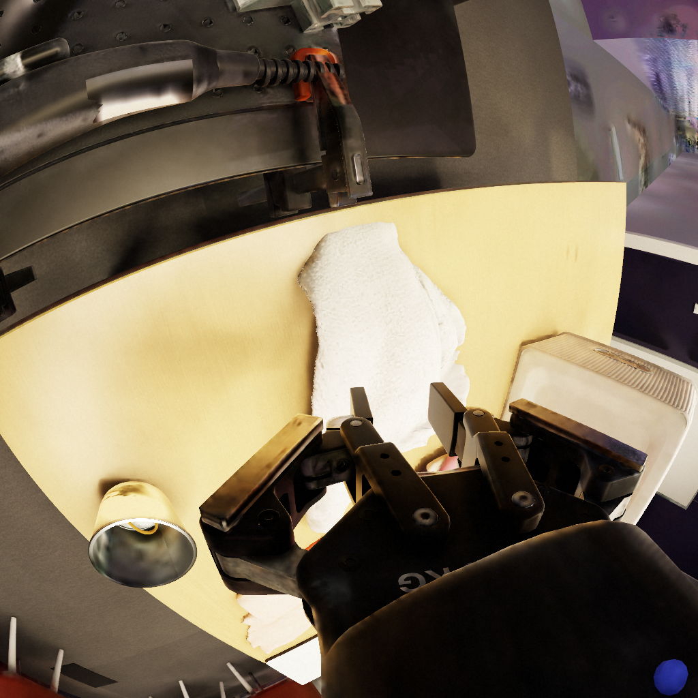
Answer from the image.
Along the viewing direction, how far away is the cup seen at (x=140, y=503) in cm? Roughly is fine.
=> The depth is 18 cm.
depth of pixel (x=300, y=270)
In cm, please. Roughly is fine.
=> Close to 24 cm.
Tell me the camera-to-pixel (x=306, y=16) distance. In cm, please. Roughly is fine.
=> Pixel (x=306, y=16) sits about 14 cm away.
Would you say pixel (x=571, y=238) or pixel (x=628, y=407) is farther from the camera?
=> It's pixel (x=571, y=238).
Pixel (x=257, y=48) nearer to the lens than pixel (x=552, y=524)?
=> Nope.
